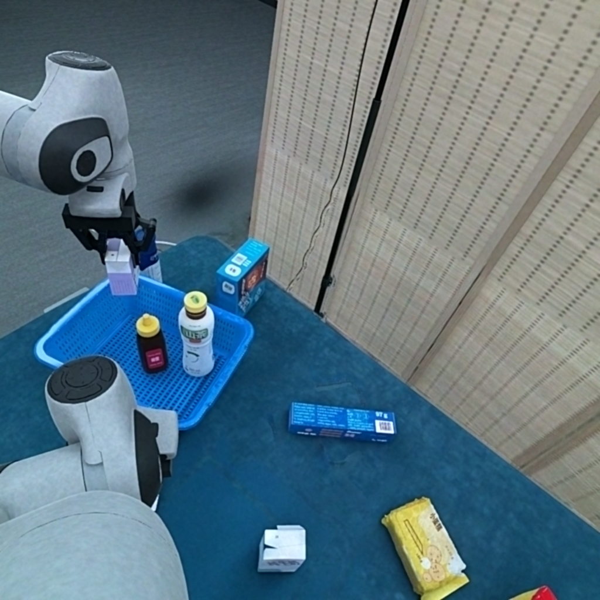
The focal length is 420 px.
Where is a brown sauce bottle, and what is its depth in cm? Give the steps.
Pixel: (148, 357)
Opposite edges: (138, 354), (167, 349)
Size in the image = √((167 − 138)² + (354 − 349)²) = 29 px
Physical size ≈ 5.6 cm
Depth = focal length × physical size ÷ size in the image = 420 × 5.6 ÷ 29 = 81.1 cm
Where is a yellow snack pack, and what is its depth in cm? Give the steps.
Pixel: (435, 578)
Opposite edges: (402, 562), (449, 536)
Size in the image = √((449 − 402)² + (562 − 536)²) = 54 px
Physical size ≈ 9.2 cm
Depth = focal length × physical size ÷ size in the image = 420 × 9.2 ÷ 54 = 71.6 cm
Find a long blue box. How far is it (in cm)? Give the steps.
Pixel: (358, 425)
Opposite edges: (288, 417), (395, 428)
Size in the image = √((395 − 288)² + (428 − 417)²) = 108 px
Physical size ≈ 21.8 cm
Depth = focal length × physical size ÷ size in the image = 420 × 21.8 ÷ 108 = 84.8 cm
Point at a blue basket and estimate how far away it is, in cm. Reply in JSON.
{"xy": [48, 357], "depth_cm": 77.5}
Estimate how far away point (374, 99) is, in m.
0.987
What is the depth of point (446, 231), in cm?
128.3
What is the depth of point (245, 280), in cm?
93.6
